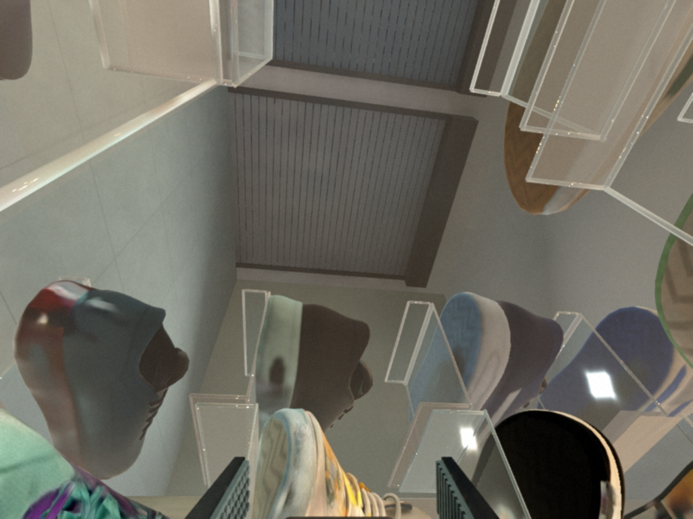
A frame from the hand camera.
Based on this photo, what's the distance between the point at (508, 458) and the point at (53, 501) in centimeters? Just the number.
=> 26.0
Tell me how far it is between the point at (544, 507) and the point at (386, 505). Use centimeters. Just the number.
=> 10.8
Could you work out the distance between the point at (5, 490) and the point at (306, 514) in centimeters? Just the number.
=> 13.7
